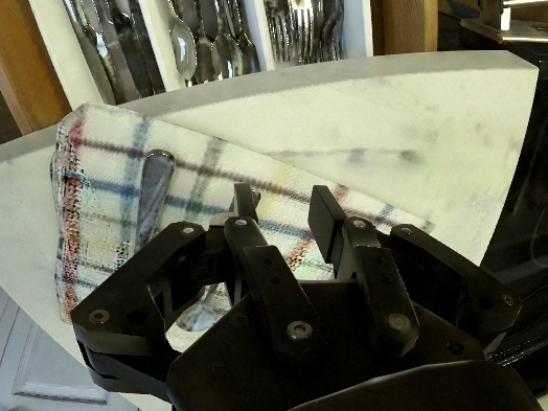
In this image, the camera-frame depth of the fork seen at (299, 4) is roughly 10.8 inches.
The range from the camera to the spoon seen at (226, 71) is 12.5 inches.
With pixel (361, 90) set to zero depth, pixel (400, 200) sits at 2.3 inches.
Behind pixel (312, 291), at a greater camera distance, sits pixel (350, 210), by 5.9 inches.
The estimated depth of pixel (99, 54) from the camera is 11.7 inches.
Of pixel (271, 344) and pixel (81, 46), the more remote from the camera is pixel (81, 46).
